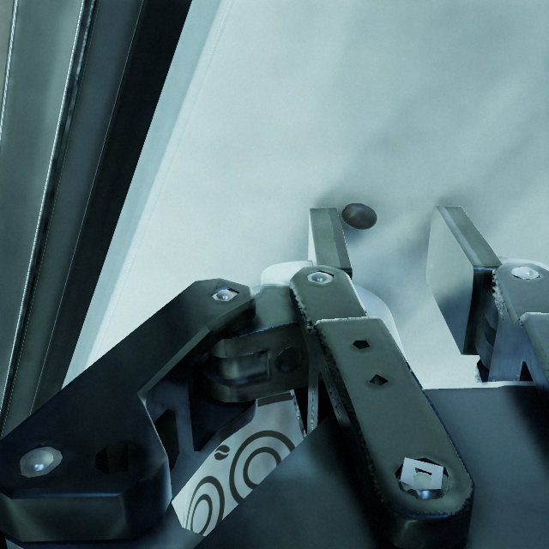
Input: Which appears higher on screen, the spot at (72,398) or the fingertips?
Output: the fingertips
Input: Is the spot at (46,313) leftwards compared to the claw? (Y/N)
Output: Y
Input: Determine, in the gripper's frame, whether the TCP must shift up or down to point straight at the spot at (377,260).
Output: down
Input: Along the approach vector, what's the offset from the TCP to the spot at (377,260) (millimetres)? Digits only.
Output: 11
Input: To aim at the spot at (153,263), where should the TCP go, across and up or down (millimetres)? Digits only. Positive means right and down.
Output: -61, 9
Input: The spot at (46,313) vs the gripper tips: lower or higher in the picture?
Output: lower
